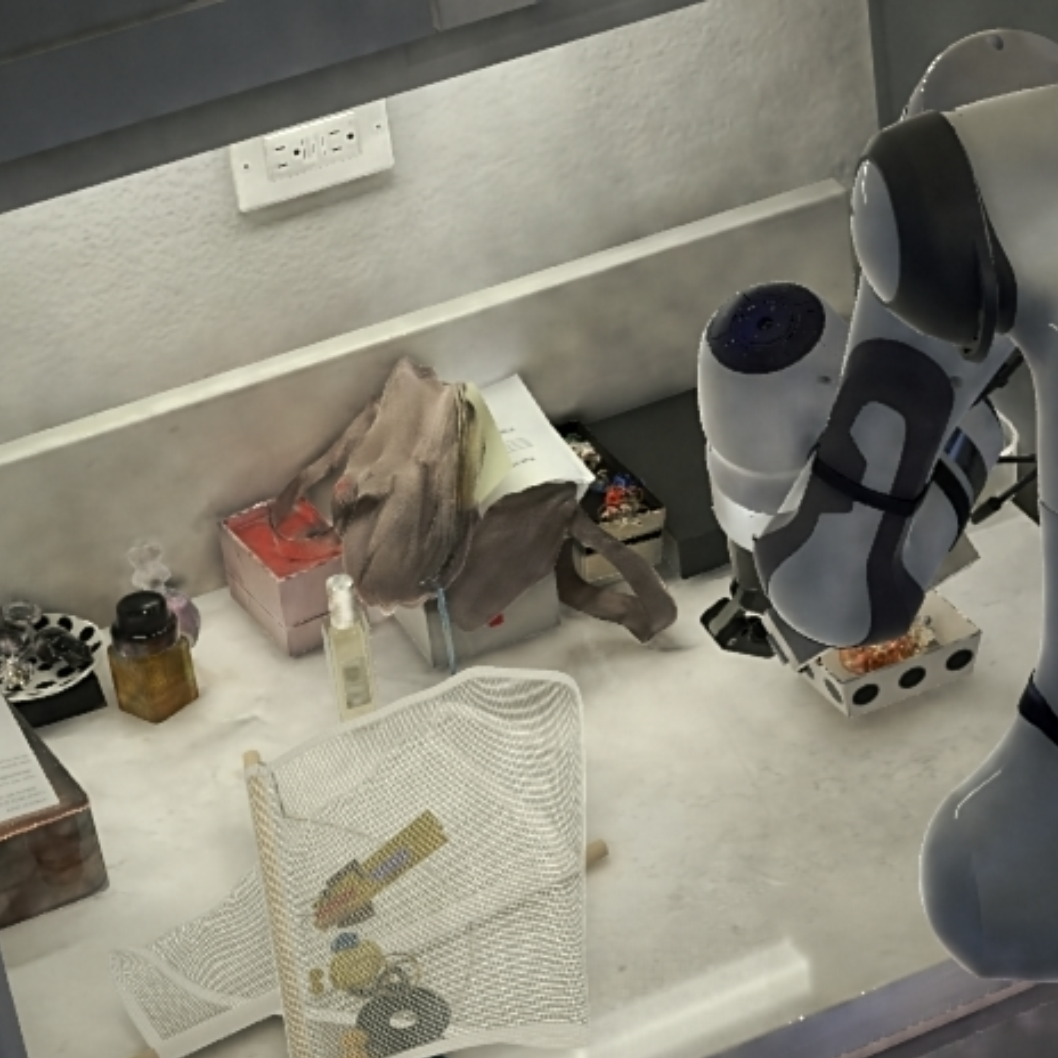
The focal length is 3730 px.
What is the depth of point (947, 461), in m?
2.131
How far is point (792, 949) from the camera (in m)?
2.255
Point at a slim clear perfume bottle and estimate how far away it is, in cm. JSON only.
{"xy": [361, 687], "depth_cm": 244.5}
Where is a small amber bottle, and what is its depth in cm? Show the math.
Location: (156, 701)
Endpoints: (114, 687), (193, 671)
Size in the image = sqrt((193 - 114)^2 + (687 - 671)^2) = 81 px
Actual size ≈ 5.4 cm
Depth = focal length * actual size / size in the image = 3730 * 5.4 / 81 = 248.7 cm
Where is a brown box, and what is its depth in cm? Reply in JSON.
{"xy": [35, 881], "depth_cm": 231.9}
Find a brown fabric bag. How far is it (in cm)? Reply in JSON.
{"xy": [445, 548], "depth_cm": 245.9}
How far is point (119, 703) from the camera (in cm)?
250.7
